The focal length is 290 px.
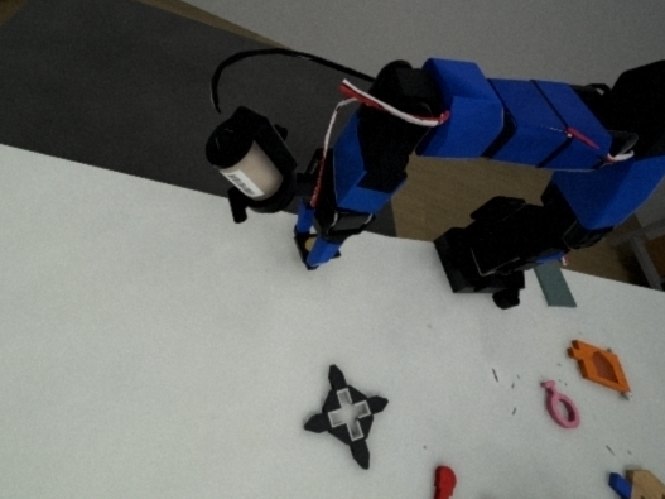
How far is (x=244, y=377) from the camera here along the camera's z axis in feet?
0.81

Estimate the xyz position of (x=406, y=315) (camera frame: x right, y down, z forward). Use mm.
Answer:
(78, 79, 362)

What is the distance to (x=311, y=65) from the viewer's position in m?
0.68

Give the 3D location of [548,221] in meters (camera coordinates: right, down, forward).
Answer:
(0.197, -0.024, 0.333)

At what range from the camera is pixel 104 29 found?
470mm

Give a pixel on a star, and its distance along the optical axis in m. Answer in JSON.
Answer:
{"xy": [358, 445], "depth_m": 0.257}

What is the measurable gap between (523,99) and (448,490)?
31.2cm

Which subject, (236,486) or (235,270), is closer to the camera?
(236,486)

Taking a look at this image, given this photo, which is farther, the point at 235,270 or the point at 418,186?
the point at 418,186

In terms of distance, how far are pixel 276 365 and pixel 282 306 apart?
0.06 meters

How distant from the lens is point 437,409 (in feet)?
1.04

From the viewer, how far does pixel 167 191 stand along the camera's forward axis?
0.30 m

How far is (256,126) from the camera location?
5.85 inches

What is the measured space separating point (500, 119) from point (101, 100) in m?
0.52

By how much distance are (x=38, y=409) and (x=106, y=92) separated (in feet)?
1.51

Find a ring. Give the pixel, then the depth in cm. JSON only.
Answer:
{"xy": [573, 409], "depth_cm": 38.7}

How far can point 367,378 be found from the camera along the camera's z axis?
0.984 feet

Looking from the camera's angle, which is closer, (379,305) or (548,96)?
(548,96)

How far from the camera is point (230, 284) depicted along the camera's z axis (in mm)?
282
